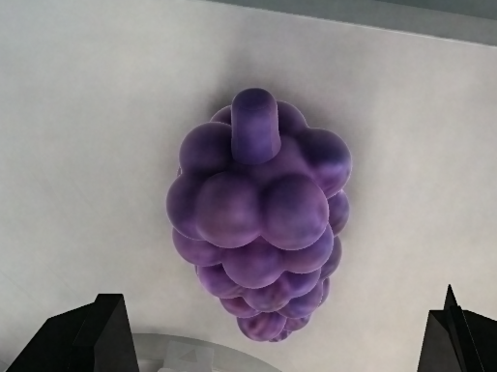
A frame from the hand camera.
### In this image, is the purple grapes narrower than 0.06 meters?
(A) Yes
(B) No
A

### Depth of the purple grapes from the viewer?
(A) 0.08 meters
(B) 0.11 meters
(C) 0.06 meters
B

